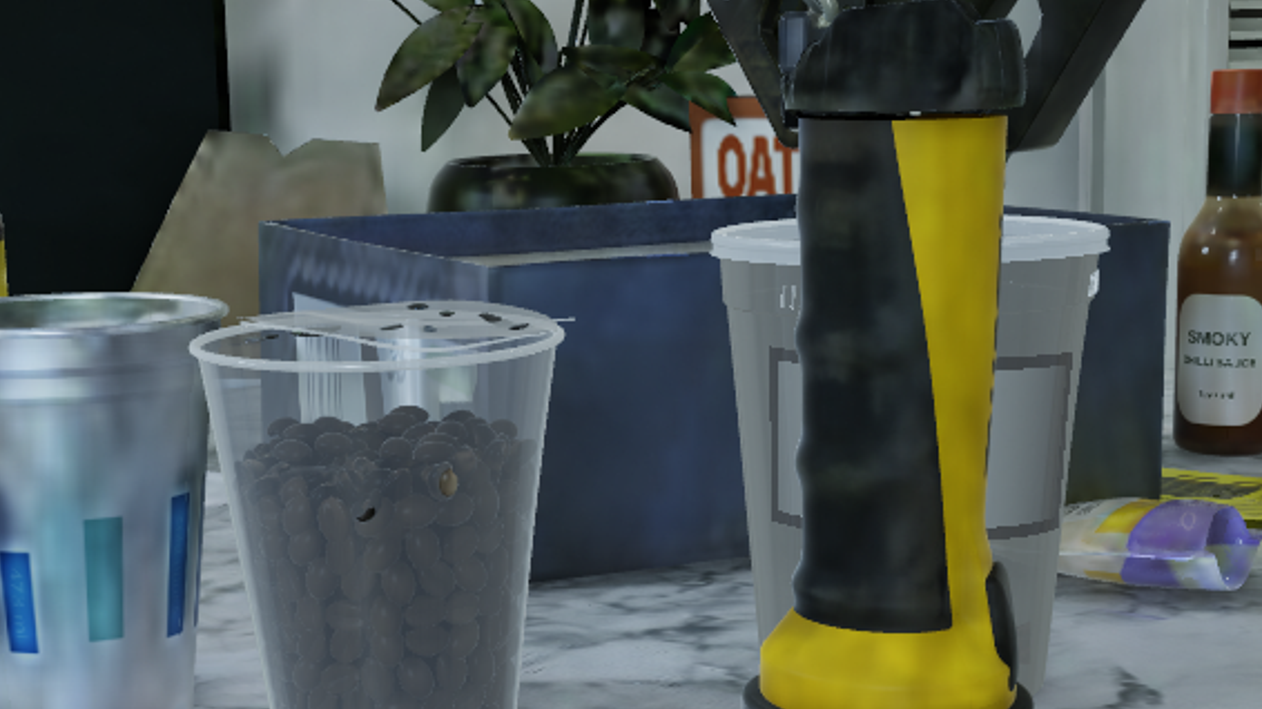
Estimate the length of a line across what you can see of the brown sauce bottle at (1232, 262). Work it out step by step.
Real size: about 15.8 cm
Edges: (1225, 456), (1238, 113)
Apparent size = sqrt((1238 - 1225)^2 + (456 - 113)^2) = 343 px
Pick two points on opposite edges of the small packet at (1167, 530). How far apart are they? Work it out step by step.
Real size: about 3.1 cm
Edges: (1165, 588), (1169, 499)
Apparent size = sqrt((1169 - 1165)^2 + (588 - 499)^2) = 89 px
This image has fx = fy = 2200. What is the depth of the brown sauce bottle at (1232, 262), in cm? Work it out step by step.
Distance from the camera = focal length * real size / apparent size = 2200 * 15.8 / 343 = 101.3 cm
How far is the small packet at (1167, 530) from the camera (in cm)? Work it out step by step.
Distance from the camera = focal length * real size / apparent size = 2200 * 3.1 / 89 = 76.6 cm
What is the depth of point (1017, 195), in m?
1.99
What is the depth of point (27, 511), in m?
0.61
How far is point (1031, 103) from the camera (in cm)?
61.2
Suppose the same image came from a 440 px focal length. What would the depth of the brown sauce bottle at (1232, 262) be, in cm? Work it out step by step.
Distance from the camera = focal length * real size / apparent size = 440 * 15.8 / 343 = 20.3 cm
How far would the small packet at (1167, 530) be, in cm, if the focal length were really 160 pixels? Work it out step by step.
Distance from the camera = focal length * real size / apparent size = 160 * 3.1 / 89 = 5.6 cm
